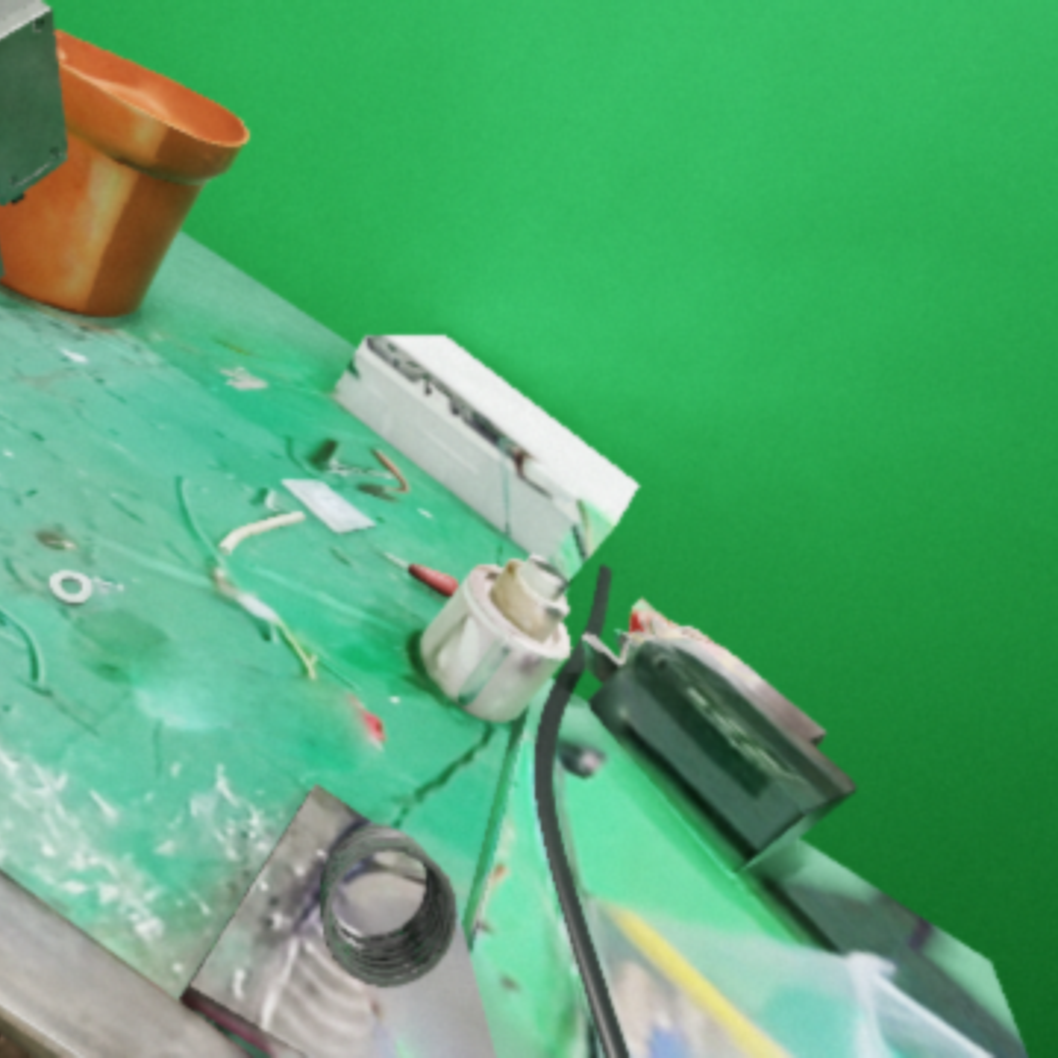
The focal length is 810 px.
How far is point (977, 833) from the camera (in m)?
0.915
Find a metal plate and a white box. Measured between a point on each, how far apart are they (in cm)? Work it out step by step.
Metal plate: pixel (392, 938), depth ≈ 26.3 cm
White box: pixel (465, 451), depth ≈ 63.8 cm
Difference across the image ≈ 19.7 cm
Depth difference = 63.8 - 26.3 = 37.5 cm
Distance = sqrt(difference across the image^2 + depth difference^2) = sqrt(19.7^2 + 37.5^2) = 42.4 cm
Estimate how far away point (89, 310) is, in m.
0.528
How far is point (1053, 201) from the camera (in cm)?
66.1
